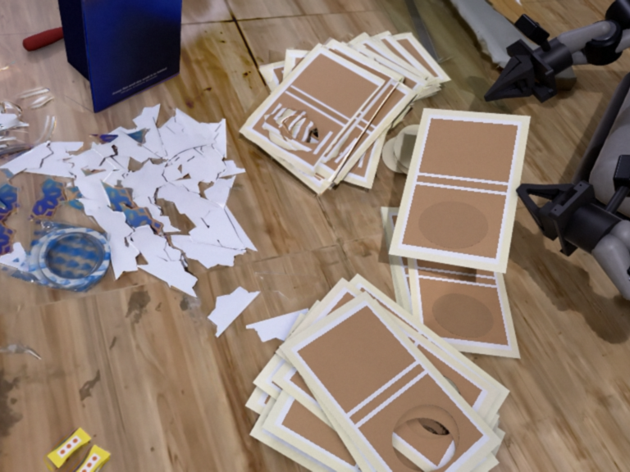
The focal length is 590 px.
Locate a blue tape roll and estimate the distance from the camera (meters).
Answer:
(77, 270), 0.829 meters

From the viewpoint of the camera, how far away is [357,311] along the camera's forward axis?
832 millimetres

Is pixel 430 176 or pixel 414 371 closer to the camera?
pixel 414 371

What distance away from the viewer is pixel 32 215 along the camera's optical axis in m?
0.87

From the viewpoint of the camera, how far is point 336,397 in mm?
749

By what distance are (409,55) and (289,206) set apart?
0.48 meters

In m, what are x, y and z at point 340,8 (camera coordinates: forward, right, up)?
(1.368, 0.057, 0.528)

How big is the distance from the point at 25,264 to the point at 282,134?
47.0cm

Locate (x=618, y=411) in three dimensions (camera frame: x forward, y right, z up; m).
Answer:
(0.879, 0.440, -0.255)

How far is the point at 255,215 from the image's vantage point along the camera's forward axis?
95.7 cm

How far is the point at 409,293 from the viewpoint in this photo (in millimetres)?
921

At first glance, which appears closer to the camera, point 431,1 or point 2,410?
point 2,410

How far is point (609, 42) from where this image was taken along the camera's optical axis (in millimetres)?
969

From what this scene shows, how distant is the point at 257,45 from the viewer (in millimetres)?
1225

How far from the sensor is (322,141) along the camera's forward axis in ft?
3.37

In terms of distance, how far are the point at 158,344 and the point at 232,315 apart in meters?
0.11

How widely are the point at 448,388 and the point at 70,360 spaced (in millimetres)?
499

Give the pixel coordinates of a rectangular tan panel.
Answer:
[446, 228]

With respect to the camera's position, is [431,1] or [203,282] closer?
[203,282]
